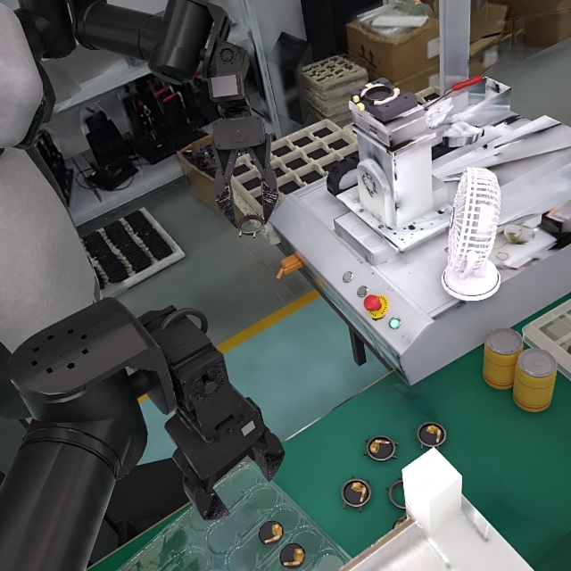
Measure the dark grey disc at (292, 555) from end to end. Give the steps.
Real size ≈ 3.7 cm
Endpoints: (282, 566), (302, 547)
Size in pixels = √((302 - 282)² + (566 - 547)²) = 28 px
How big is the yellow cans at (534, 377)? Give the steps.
Real size ≈ 10.2 cm
Endpoints: (528, 411), (540, 348)
Size in pixels = √((540 - 528)² + (411 - 348)²) = 64 px
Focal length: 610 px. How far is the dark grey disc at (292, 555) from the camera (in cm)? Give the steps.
Distance = focal length · real size / size in pixels = 610 · 3.7 / 28 = 80.6 cm
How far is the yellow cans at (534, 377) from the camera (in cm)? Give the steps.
Distance = focal length · real size / size in pixels = 610 · 10.2 / 64 = 97.2 cm
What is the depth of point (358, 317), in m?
1.04
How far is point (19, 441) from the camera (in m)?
1.00
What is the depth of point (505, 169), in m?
1.13
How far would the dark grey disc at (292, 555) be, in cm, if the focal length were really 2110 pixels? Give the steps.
Distance = focal length · real size / size in pixels = 2110 · 3.7 / 28 = 278.8 cm
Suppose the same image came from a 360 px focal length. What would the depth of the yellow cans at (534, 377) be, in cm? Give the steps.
Distance = focal length · real size / size in pixels = 360 · 10.2 / 64 = 57.4 cm
